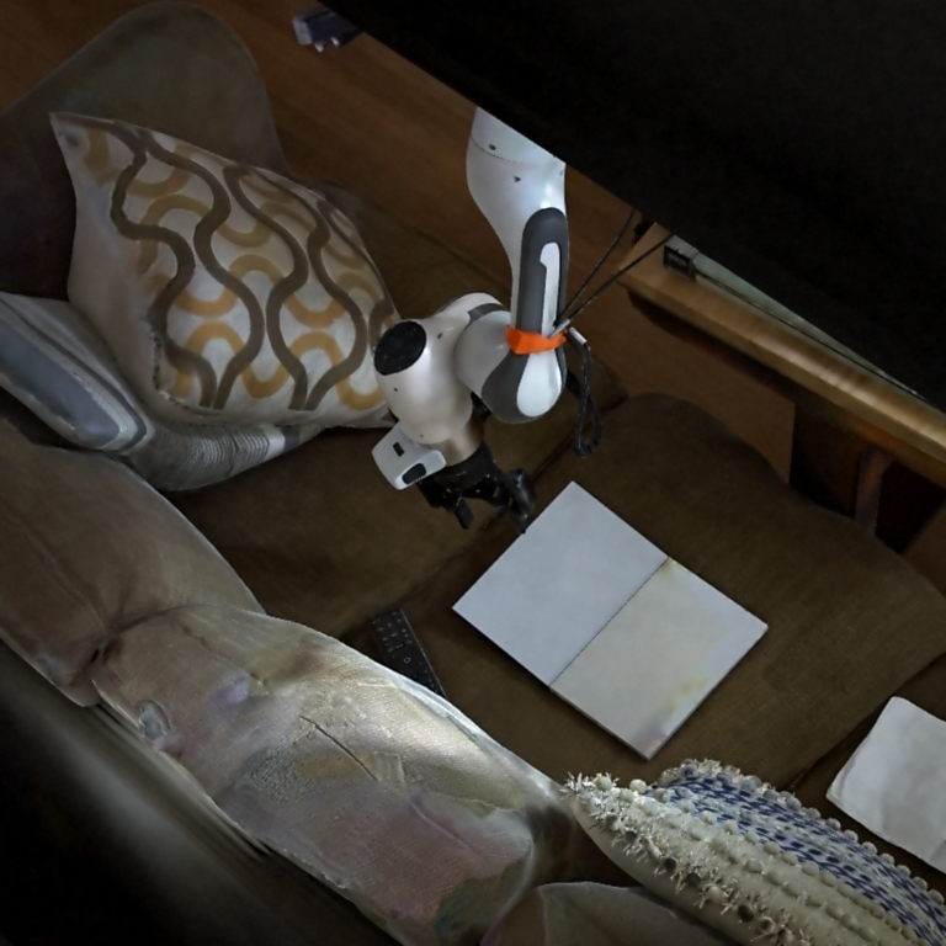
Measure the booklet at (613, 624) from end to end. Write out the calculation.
True span ~ 31.0 cm
Opposite edges: (509, 547), (708, 694)
Span in pixels = sqrt((708 - 509)**2 + (694 - 547)**2) = 247 px
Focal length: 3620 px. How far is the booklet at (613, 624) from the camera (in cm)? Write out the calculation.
Distance = focal length * true span / span in pixels = 3620 * 31.0 / 247 = 454.3 cm
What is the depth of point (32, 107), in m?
4.579
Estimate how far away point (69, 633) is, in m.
3.958
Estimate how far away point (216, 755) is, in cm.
388.6
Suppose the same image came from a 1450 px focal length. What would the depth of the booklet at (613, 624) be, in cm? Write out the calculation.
Distance = focal length * true span / span in pixels = 1450 * 31.0 / 247 = 182.0 cm
